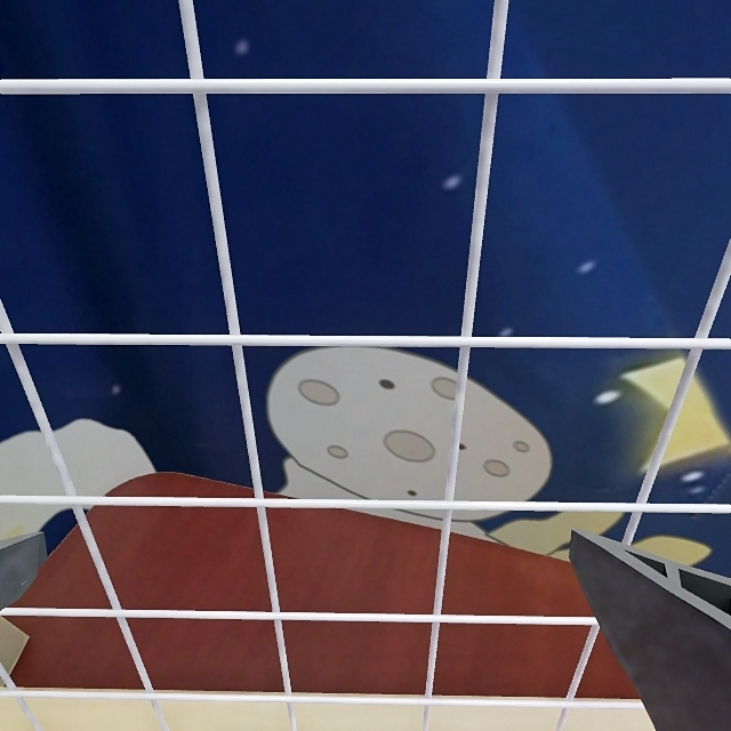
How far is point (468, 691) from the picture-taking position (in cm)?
28.4

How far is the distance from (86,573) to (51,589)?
0.059 ft

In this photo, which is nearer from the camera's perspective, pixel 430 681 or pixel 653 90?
pixel 653 90

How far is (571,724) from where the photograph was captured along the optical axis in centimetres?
25.1

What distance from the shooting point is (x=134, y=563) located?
1.130 feet

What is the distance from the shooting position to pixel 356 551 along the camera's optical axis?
1.152ft

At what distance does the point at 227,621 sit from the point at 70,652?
78 millimetres

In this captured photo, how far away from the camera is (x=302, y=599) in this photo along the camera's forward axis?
32.5 centimetres

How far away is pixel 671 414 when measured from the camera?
13.9 centimetres

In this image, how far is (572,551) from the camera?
0.085 m

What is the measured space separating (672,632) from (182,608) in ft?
1.010

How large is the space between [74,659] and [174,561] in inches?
2.65

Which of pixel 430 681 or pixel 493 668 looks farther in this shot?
pixel 493 668

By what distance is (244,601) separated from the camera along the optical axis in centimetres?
32.4

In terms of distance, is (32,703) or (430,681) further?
(32,703)

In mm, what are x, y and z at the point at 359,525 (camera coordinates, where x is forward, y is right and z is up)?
(367, -4, -98)

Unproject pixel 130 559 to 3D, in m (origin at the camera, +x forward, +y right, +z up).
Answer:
(0.347, -0.136, -0.112)
